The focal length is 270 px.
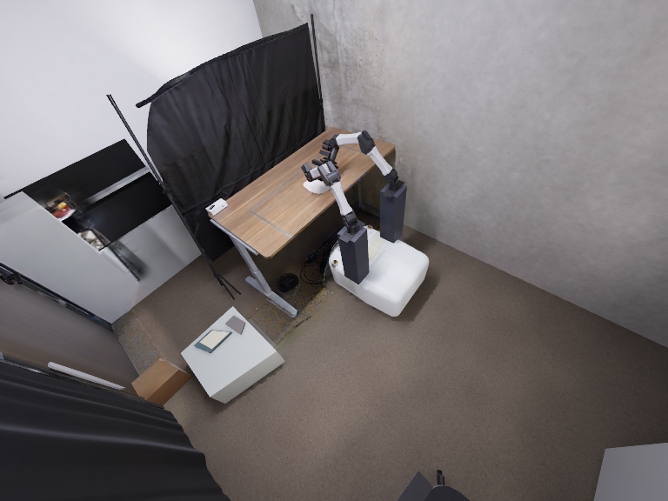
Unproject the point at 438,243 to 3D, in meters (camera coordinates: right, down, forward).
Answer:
(1.047, -0.065, 2.703)

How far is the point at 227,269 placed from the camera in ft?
9.281

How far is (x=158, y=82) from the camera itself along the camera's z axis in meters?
2.122

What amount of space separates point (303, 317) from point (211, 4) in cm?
265.3

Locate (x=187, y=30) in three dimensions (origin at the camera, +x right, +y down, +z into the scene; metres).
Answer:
(-1.146, -1.718, 2.116)

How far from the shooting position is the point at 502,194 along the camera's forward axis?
77.85 inches

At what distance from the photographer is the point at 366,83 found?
7.018 feet

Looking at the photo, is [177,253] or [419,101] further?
[177,253]

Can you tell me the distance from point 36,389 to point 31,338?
1.774ft

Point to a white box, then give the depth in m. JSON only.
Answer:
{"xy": [234, 370], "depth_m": 1.917}

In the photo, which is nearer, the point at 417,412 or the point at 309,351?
the point at 417,412

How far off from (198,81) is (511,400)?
2917 mm

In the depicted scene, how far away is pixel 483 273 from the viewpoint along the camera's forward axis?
7.995 ft

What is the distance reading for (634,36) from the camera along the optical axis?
1150 millimetres

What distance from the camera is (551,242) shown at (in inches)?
77.13

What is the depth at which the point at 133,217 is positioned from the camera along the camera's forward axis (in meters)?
2.378

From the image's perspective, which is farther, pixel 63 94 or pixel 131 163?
pixel 131 163

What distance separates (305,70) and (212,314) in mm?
2270
